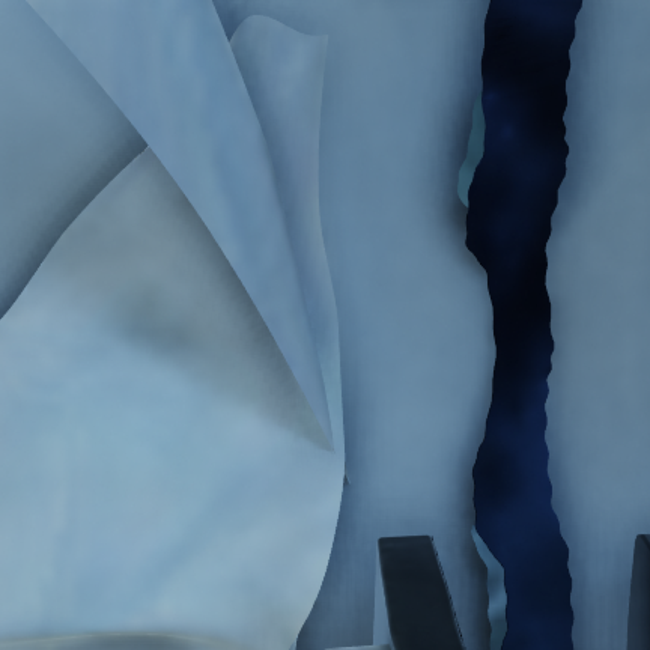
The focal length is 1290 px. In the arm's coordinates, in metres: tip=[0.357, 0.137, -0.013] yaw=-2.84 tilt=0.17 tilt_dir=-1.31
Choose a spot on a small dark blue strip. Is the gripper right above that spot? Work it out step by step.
Small dark blue strip: pixel (528, 33)
Spot straight below the gripper: (512, 581)
Error right in the image ≈ -0.001 m
Error up in the image ≈ 0.073 m
Image right, in the arm's axes = (cos(yaw), sin(yaw)) = (cos(-2.84), sin(-2.84)) = (-0.955, -0.297)
Image up, in the arm's axes = (-sin(yaw), cos(yaw)) = (0.297, -0.955)
Move = error right * image right + error up * image up = -0.001 * (-0.955, -0.297) + 0.073 * (0.297, -0.955) = (0.023, -0.069) m
New position = tip + move = (0.357, 0.137) + (0.023, -0.069) = (0.380, 0.068) m
Distance to move = sqrt(0.023^2 + (-0.069)^2) = 0.073 m
Lined up (within 0.02 m)? 0.073 >= 0.02, so no
